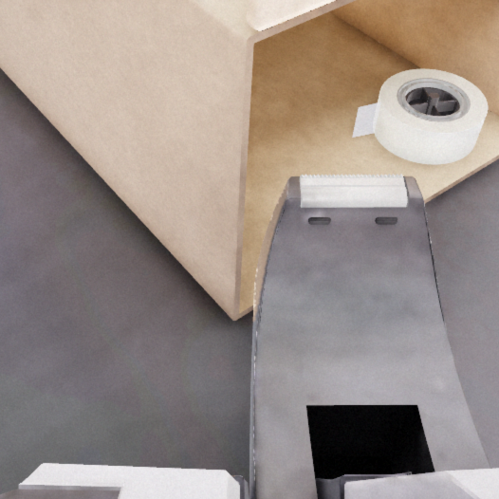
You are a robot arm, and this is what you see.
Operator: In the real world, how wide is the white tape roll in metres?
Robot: Approximately 0.049 metres.
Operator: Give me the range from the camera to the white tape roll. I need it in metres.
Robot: Approximately 0.295 metres.
